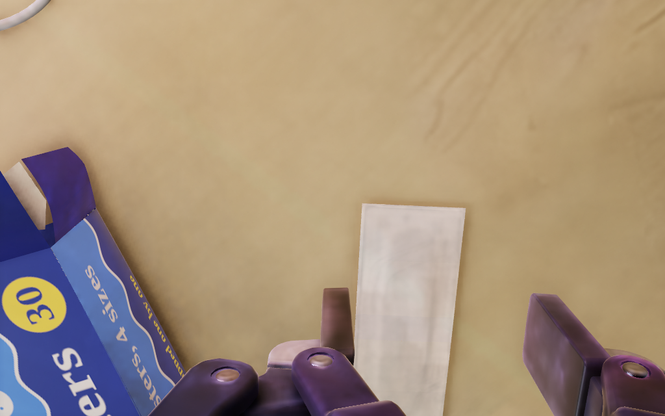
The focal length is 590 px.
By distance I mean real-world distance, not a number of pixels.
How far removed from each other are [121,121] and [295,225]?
0.07 metres

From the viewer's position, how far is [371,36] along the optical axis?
0.617ft

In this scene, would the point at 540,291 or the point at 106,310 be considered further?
the point at 540,291

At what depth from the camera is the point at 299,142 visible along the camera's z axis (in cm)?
19.7

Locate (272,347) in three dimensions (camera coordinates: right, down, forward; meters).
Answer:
(-0.022, 0.052, 0.219)

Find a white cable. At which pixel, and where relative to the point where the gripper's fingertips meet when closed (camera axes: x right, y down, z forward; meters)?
[4, 22], offset (-0.131, -0.089, 0.014)

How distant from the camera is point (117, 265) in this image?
19.6 centimetres

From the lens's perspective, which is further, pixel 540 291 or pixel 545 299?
pixel 540 291

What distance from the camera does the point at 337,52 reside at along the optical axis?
0.621 feet

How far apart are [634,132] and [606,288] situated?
0.186ft

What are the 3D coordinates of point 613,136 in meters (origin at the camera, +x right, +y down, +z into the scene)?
(0.094, -0.024, 0.198)

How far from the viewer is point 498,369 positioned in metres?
0.22

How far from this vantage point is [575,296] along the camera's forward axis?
21.4cm

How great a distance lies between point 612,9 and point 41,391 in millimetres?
211

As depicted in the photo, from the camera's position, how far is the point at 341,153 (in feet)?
0.65

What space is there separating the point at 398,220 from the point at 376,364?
0.185 feet

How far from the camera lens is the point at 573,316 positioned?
0.491ft

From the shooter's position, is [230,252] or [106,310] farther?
[230,252]
